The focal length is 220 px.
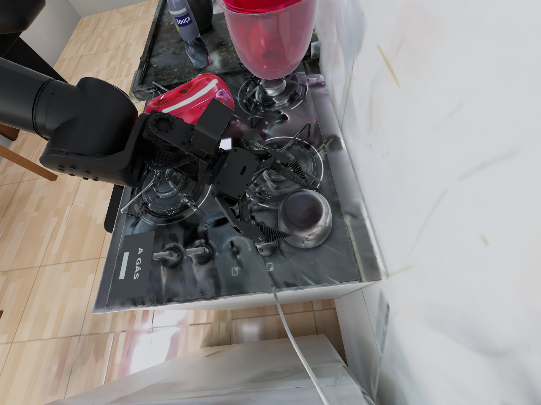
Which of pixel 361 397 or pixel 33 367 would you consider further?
pixel 33 367

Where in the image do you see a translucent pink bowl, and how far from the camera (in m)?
[266,40], 0.439 m

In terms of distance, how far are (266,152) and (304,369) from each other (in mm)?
497

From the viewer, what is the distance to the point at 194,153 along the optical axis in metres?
0.288

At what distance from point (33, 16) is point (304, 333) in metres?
1.527

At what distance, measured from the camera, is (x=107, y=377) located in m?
1.200

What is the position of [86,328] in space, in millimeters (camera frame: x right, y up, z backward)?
(-1107, -758, -1332)

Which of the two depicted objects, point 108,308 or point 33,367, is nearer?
point 108,308

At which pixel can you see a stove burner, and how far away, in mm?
(191, 187), 500 mm

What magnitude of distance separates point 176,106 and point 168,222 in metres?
0.249

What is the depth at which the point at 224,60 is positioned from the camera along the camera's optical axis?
0.715m

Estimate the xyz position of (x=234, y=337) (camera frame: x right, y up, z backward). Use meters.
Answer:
(-0.195, -0.728, -1.192)

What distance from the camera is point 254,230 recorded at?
0.332 m

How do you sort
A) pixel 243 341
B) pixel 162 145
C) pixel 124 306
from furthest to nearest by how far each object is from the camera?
pixel 243 341 → pixel 124 306 → pixel 162 145

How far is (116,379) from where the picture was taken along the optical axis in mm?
1191

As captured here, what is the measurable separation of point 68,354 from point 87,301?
0.927ft

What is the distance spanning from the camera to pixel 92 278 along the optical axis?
1468 millimetres

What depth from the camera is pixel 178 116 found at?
455 millimetres

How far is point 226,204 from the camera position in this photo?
13.05 inches

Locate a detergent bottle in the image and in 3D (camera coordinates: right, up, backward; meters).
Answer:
(194, 49), at (-0.227, 0.454, -0.657)
